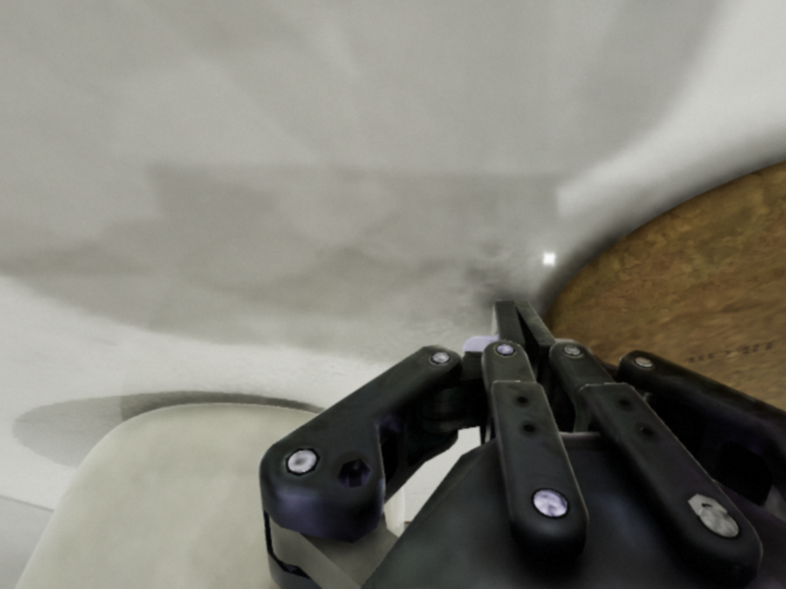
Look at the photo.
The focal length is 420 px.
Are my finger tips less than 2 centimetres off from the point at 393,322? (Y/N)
N.
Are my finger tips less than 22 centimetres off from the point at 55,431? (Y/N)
N.
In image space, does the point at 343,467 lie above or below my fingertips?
Below.
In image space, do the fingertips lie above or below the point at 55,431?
Above.
